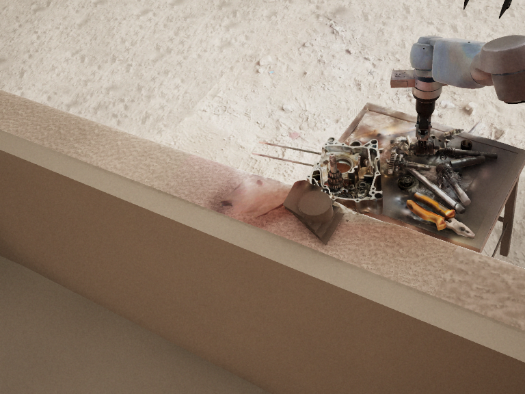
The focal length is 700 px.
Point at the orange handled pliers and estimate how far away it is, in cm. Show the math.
Pixel: (425, 216)
Endpoints: (407, 199), (474, 235)
Size in pixels = sqrt((474 - 407)^2 + (235 - 199)^2) = 76 px
Physical size ≈ 19.7 cm
Depth = focal length * physical size / size in pixels = 700 * 19.7 / 76 = 181.4 cm
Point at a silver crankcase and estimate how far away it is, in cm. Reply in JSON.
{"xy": [361, 195], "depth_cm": 188.7}
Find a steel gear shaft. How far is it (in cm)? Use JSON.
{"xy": [400, 164], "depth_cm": 190.6}
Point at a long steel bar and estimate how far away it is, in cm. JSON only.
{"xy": [434, 189], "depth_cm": 185.9}
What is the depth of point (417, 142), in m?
1.88
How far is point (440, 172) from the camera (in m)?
1.88
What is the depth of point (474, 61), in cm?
141.5
